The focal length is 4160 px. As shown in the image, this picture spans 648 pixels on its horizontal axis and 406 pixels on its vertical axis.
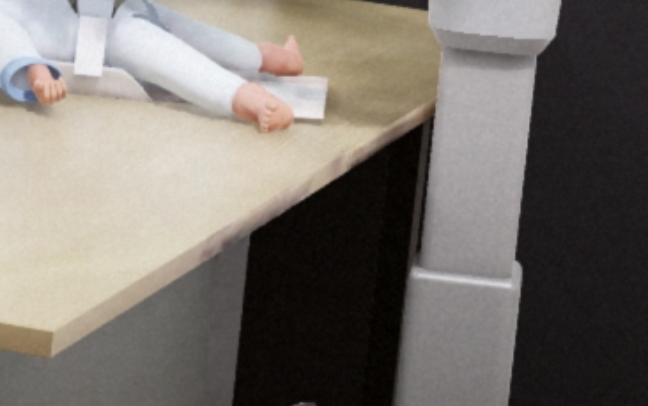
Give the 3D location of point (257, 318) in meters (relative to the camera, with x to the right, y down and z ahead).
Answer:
(-0.086, 0.150, 5.399)

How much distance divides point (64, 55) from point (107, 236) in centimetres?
67.6

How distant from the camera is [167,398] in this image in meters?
5.456

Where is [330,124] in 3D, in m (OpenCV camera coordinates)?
(0.007, -0.084, 4.466)

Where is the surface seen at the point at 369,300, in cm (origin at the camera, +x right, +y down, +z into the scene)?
(5.8, 12.5, 535.2)

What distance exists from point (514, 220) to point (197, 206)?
549mm

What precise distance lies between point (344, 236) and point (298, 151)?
1.043 meters

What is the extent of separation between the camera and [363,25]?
16.740 feet

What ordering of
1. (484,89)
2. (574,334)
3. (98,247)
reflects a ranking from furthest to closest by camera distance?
(574,334), (484,89), (98,247)

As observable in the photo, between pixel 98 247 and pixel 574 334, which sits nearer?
pixel 98 247

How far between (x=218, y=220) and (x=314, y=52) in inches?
37.80

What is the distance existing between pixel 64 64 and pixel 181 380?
1057mm

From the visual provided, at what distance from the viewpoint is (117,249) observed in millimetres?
3790

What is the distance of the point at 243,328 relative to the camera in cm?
540.7

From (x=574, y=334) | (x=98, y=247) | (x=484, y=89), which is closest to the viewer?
(x=98, y=247)

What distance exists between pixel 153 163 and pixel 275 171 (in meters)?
0.126

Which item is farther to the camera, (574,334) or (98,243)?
(574,334)

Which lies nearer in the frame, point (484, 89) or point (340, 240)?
point (484, 89)

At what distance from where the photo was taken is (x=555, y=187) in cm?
525.6

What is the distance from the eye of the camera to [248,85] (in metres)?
4.415

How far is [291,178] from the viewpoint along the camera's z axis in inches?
164.39

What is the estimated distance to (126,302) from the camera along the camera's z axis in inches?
144.12

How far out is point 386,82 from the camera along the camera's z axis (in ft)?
15.571
